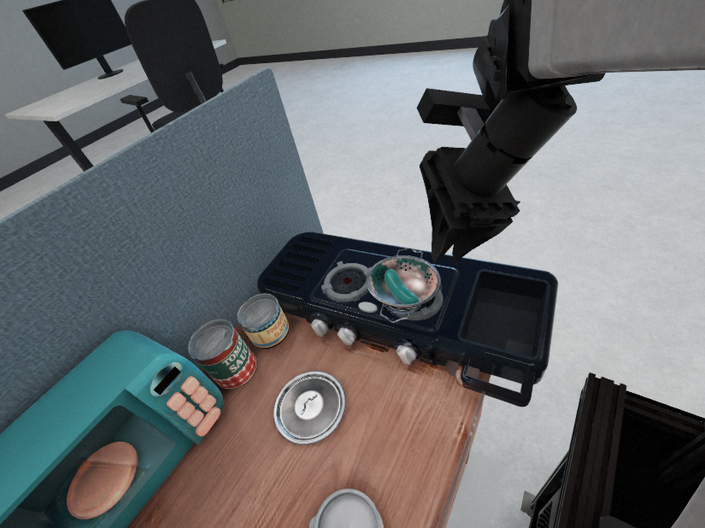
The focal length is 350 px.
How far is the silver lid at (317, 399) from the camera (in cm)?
44.3
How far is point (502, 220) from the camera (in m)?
0.385
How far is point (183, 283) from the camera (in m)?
0.506
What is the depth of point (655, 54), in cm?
14.1
